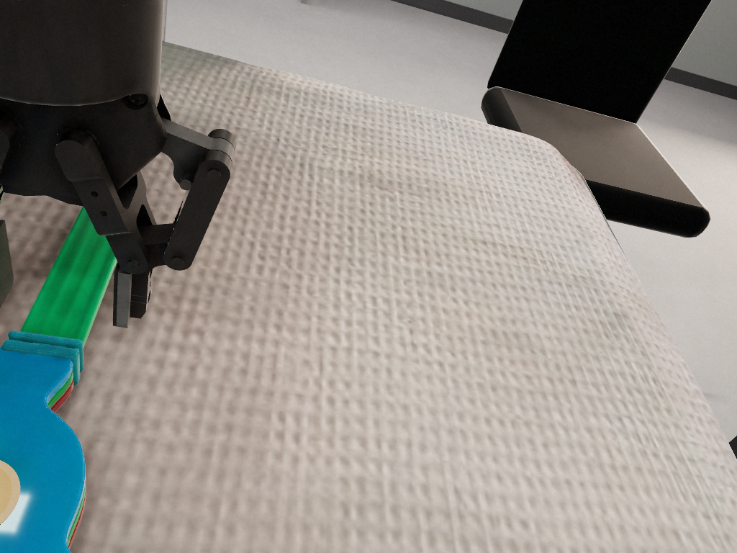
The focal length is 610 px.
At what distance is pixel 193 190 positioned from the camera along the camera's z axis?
0.778 ft

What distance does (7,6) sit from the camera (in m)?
0.17

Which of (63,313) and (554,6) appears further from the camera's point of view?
(554,6)

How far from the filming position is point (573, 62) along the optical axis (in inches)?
54.75

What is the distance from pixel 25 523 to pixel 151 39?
17.2cm

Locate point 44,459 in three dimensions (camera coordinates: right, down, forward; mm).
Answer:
(-124, 70, 233)

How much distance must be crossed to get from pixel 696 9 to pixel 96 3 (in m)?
1.49

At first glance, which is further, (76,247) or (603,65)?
(603,65)

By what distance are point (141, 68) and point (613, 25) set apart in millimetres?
1381

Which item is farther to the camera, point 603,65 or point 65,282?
point 603,65

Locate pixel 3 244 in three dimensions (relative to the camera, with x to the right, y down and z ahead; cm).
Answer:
(-16.2, -1.4, 27.1)

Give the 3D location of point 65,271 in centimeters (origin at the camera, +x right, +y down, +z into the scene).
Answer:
(-15.5, -0.2, 31.2)

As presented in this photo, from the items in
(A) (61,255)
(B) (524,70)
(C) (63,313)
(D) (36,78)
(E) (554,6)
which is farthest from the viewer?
(B) (524,70)

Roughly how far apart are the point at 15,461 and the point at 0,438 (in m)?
0.01

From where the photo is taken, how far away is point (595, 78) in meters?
1.42

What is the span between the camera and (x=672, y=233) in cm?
122.9

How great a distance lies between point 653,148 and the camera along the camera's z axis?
1.39 meters

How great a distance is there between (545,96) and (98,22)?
4.603 ft

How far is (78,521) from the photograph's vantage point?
232 mm

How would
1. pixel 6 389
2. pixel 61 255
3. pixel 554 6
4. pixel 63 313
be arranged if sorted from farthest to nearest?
pixel 554 6
pixel 61 255
pixel 63 313
pixel 6 389

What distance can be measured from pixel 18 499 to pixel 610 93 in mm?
1502

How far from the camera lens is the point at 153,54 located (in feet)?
0.68

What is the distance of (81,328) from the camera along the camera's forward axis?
28.9 centimetres
